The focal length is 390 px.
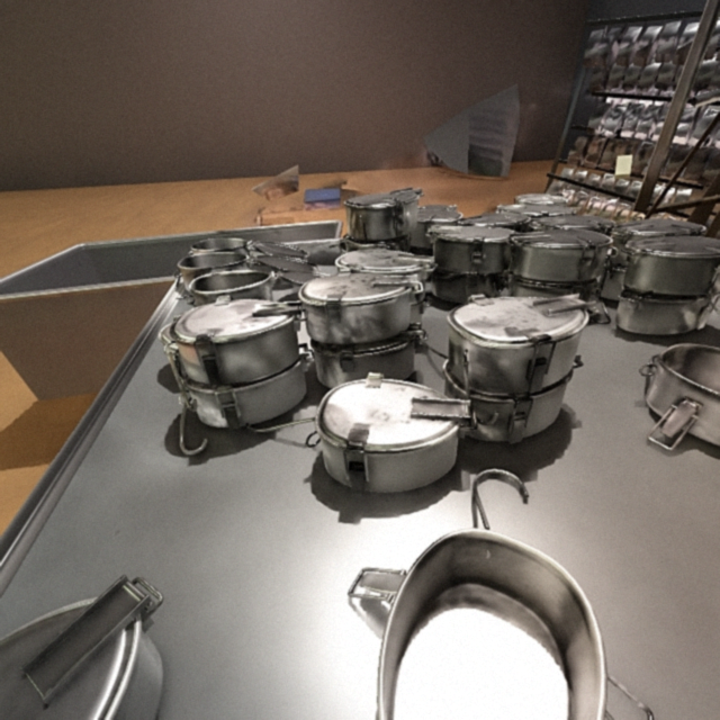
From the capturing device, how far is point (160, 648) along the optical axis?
297mm

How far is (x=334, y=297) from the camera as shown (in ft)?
1.715

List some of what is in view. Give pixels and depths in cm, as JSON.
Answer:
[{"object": "open metal container", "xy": [685, 380], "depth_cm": 44.0}, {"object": "closed metal container", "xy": [213, 335], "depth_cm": 44.6}]

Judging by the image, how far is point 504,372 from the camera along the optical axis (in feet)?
1.361

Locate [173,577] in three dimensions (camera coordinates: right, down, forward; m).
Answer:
(-0.164, 0.192, 0.344)

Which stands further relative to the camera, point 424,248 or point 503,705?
point 424,248

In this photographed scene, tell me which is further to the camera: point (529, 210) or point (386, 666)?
point (529, 210)

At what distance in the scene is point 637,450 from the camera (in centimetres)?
43.9

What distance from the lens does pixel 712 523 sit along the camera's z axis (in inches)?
14.09

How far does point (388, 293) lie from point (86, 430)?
1.426 ft

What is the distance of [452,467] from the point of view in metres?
0.434

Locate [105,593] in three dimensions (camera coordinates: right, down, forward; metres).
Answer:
(-0.170, 0.156, 0.261)

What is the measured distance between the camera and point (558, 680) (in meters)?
0.261

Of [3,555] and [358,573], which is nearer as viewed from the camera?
[358,573]

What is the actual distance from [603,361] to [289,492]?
503 millimetres

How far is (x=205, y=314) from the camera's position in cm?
49.7

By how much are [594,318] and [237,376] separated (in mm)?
641

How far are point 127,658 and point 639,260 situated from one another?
79.4cm
